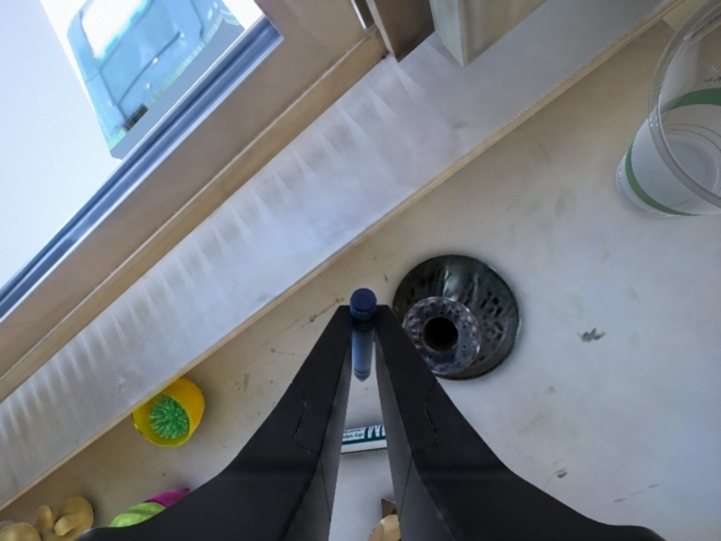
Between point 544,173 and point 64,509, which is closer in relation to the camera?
point 544,173

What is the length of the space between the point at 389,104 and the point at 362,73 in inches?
1.08

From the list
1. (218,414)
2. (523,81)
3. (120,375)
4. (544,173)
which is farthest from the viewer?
(218,414)

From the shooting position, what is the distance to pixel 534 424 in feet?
0.797

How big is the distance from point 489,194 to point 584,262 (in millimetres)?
79

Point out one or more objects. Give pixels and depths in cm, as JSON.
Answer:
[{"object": "blue crayon", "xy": [363, 326], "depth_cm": 10.7}]

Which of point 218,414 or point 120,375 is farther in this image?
point 218,414

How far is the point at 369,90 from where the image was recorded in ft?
0.703

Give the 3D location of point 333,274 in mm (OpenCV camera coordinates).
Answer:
(-23, 4, 298)

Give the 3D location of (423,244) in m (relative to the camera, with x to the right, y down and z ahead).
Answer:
(0.050, -0.020, 0.273)

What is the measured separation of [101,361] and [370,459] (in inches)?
9.24

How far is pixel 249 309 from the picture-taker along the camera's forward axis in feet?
0.784

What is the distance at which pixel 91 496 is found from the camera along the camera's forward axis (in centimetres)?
38.9

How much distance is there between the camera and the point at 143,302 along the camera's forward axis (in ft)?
0.894

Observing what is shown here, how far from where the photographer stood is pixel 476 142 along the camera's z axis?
0.630 feet

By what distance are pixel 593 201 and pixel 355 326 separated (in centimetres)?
21.3

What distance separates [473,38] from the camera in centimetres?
17.6

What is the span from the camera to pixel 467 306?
0.240 meters
